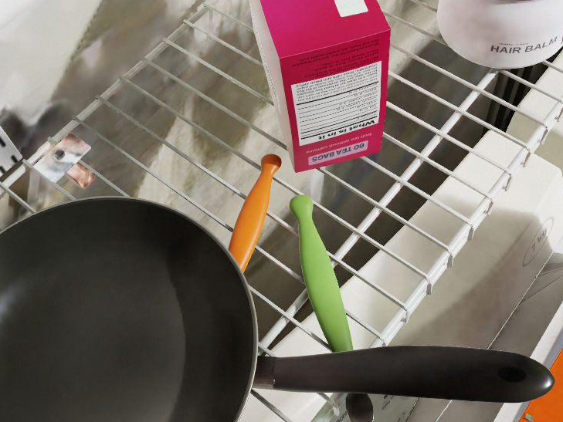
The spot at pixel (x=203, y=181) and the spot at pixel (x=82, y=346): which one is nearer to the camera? the spot at pixel (x=82, y=346)
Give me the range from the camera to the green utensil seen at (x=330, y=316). 16.7 in
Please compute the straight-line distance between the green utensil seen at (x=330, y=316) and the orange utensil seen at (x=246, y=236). 3.1 in
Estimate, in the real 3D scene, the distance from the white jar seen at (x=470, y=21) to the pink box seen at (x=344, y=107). 5.2 in
